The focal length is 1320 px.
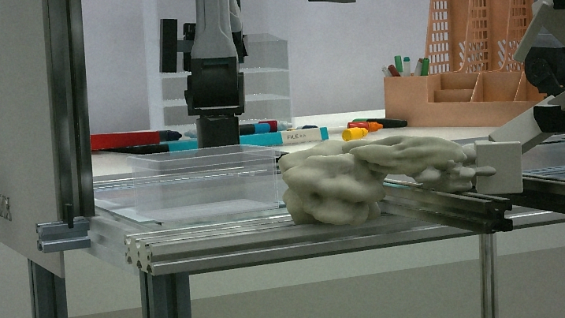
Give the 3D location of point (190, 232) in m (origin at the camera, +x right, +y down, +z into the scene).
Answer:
(-0.093, 0.074, 1.338)

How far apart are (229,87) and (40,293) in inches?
15.86

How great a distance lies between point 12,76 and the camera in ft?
5.27

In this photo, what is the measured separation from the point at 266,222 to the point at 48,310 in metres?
0.49

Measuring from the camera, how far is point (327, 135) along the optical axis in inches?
86.25

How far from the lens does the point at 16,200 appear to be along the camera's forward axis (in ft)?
5.41

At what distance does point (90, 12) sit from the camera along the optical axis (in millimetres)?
2577

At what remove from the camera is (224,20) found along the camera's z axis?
1917 mm

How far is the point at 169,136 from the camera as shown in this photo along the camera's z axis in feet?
7.48

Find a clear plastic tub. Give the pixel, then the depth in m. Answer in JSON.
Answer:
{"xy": [246, 186], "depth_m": 1.363}

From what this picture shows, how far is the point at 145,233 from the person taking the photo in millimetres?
1348

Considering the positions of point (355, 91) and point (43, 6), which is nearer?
point (43, 6)

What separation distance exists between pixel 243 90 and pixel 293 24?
87.0 centimetres

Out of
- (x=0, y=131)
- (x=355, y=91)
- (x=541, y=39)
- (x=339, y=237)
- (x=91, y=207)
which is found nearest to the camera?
(x=339, y=237)

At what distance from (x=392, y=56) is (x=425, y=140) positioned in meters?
1.58

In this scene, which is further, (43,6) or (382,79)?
(382,79)

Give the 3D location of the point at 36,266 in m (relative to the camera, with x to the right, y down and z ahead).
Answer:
(-0.323, 0.141, 1.737)

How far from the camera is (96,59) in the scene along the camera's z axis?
8.495ft
